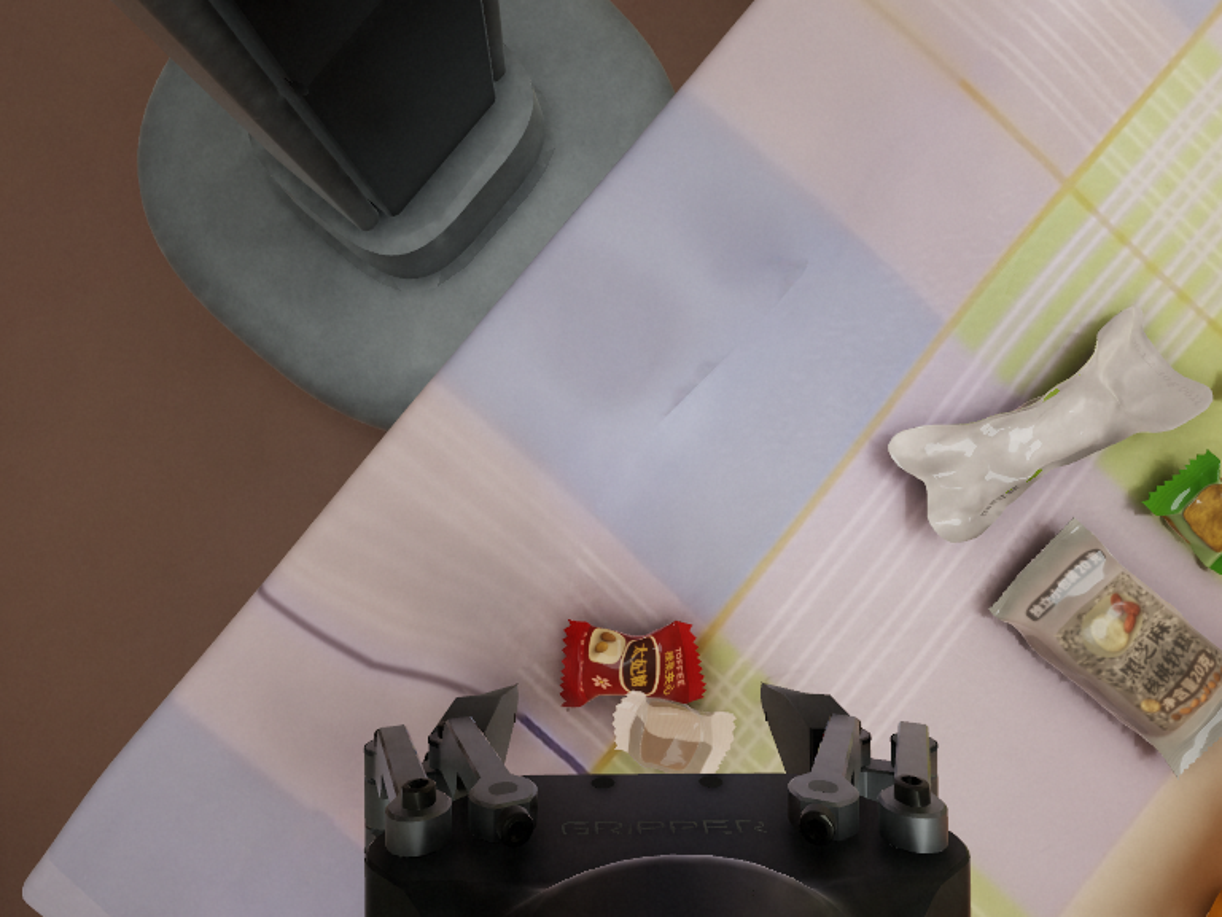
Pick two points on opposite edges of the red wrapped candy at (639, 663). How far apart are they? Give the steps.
Actual size ≈ 4.8 cm
Edge pixels: (563, 663), (699, 663)
Size in the image = 699 - 563 = 136 px
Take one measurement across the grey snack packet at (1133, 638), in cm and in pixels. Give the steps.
Actual size ≈ 4.1 cm
Edge pixels: (1086, 692), (1167, 601)
Size in the image = √((1167 - 1086)² + (692 - 601)²) = 122 px
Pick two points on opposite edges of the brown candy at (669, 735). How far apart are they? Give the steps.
Actual size ≈ 4.4 cm
Edge pixels: (612, 722), (728, 749)
Size in the image = √((728 - 612)² + (749 - 722)²) = 119 px
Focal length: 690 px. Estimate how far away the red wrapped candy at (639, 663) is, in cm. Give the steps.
Depth = focal length × actual size / size in the image = 690 × 4.8 / 136 = 24.4 cm
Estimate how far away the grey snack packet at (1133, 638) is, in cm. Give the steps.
Depth = focal length × actual size / size in the image = 690 × 4.1 / 122 = 23.2 cm
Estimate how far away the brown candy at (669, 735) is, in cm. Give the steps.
Depth = focal length × actual size / size in the image = 690 × 4.4 / 119 = 25.5 cm
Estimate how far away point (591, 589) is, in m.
0.248
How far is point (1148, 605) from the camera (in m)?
0.231
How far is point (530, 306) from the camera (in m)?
0.248
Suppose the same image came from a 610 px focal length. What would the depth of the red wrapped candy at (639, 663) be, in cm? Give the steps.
Depth = focal length × actual size / size in the image = 610 × 4.8 / 136 = 21.5 cm
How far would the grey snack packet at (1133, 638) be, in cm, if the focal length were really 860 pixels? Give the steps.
Depth = focal length × actual size / size in the image = 860 × 4.1 / 122 = 28.9 cm
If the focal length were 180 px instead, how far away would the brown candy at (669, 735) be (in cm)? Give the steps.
Depth = focal length × actual size / size in the image = 180 × 4.4 / 119 = 6.7 cm
